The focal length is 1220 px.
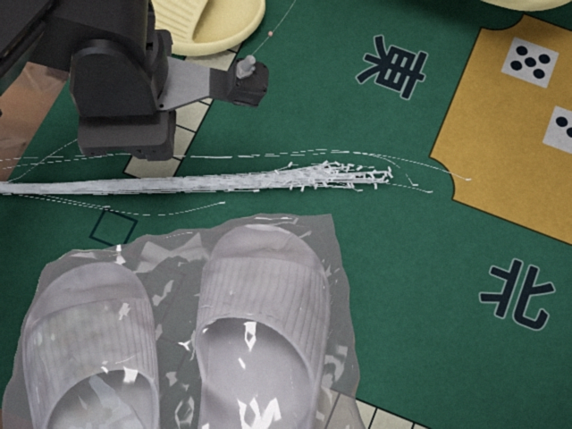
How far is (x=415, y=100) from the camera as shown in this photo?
3.621ft

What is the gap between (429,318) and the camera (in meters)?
1.007

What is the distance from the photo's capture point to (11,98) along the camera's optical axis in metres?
1.077

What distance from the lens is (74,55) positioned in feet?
2.649

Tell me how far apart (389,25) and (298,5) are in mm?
86

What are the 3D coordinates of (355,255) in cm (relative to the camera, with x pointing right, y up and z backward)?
(5.8, -3.4, -102.9)

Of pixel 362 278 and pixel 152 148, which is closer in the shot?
pixel 152 148

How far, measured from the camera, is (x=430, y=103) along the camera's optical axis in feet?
3.620

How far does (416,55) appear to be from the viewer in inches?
44.34

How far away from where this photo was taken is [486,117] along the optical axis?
1101mm

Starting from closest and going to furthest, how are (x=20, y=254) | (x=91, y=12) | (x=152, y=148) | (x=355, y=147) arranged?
(x=91, y=12) → (x=152, y=148) → (x=20, y=254) → (x=355, y=147)

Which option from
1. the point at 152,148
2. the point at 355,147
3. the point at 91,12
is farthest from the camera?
the point at 355,147

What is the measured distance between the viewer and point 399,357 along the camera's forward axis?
3.245 feet

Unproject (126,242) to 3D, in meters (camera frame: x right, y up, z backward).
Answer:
(-0.133, -0.023, -1.019)

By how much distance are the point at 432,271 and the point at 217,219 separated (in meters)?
0.186

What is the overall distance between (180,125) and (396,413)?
316 mm

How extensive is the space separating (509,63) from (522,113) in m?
0.054

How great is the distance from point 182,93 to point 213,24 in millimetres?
228

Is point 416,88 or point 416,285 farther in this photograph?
point 416,88

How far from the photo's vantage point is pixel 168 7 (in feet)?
3.535

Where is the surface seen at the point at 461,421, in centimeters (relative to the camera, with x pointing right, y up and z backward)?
(13.9, -16.4, -96.8)

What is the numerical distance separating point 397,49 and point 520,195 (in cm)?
18.1

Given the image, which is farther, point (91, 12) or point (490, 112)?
point (490, 112)
